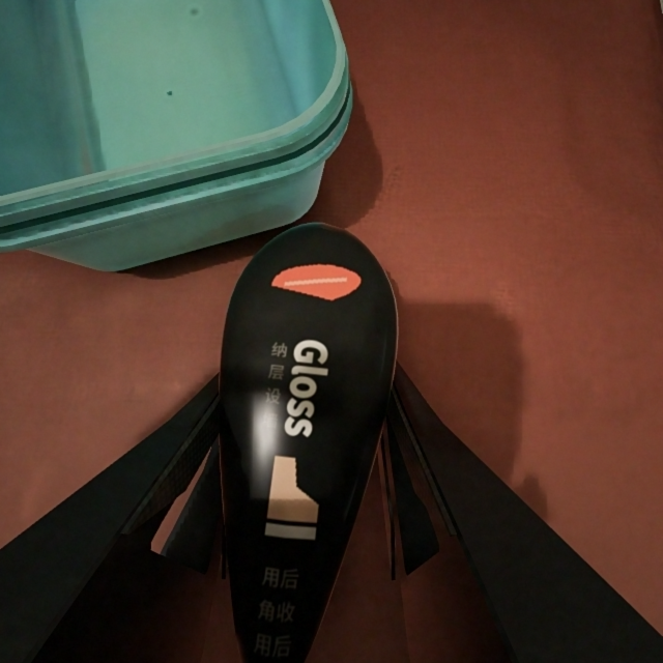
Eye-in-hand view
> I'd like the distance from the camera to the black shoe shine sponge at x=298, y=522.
It's roughly 7.1 centimeters from the lens.
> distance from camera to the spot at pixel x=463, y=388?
About 11.1 centimeters.
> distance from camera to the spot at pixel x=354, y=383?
I'd say 7.7 centimeters.
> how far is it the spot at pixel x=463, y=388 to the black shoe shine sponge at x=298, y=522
About 7.5 centimeters, straight-line.
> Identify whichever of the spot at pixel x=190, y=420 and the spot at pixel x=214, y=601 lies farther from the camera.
The spot at pixel x=214, y=601, it's more distant.
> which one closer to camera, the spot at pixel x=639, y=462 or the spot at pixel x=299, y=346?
The spot at pixel x=299, y=346 is closest.
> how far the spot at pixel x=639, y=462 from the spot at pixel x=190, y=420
Somewhere around 15.4 centimeters.
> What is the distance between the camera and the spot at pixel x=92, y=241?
Maybe 8.6 centimeters.
